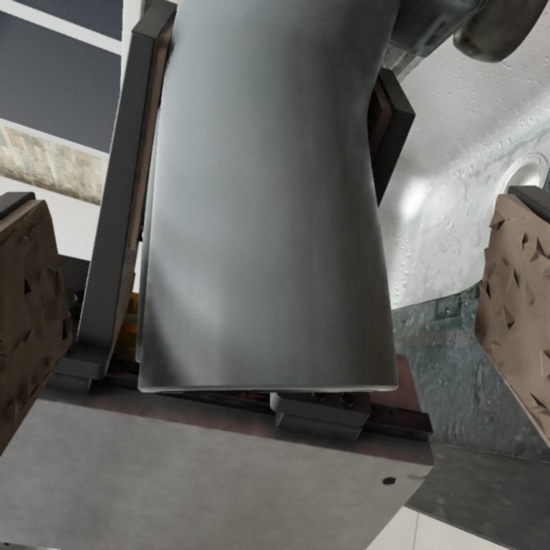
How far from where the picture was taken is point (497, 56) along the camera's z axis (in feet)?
0.407

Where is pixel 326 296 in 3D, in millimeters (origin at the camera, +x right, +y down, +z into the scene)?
(6, 3, 64)

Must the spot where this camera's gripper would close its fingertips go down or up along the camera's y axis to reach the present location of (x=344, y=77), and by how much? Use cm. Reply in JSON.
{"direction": "up", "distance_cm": 3.1}

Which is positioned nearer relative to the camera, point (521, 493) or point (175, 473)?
point (175, 473)

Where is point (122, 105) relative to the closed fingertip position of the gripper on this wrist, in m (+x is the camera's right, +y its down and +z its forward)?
(-0.027, -0.030, 0.012)

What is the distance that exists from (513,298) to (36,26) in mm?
1116

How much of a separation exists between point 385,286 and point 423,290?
78.0cm

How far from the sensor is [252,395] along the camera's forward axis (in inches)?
5.84

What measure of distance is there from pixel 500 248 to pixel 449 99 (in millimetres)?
693

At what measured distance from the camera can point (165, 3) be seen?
0.351 feet

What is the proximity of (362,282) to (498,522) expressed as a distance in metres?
0.246

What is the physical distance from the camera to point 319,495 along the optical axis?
16.3 cm

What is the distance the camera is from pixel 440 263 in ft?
2.623

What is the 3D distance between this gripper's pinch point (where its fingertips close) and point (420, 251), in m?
0.822

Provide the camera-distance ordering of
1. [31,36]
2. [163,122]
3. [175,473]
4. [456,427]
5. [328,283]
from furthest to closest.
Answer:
[31,36]
[456,427]
[175,473]
[163,122]
[328,283]

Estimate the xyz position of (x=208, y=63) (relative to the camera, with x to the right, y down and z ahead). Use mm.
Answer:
(-10, -33, 82)

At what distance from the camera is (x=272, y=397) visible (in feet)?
0.469

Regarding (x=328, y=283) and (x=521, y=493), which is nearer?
(x=328, y=283)

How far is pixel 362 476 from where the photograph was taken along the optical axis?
15.7 cm

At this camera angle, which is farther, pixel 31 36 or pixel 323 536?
pixel 31 36

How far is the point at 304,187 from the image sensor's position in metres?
0.069

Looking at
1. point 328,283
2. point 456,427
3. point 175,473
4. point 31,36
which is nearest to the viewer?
point 328,283

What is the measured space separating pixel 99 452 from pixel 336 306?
0.112 m

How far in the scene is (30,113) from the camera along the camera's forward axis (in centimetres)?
131.5

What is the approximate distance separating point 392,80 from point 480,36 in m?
0.027

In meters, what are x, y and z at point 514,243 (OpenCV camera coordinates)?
(0.033, -0.004, 0.073)

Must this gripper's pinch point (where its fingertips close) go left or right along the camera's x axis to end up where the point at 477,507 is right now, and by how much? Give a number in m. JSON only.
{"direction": "right", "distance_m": 0.105}
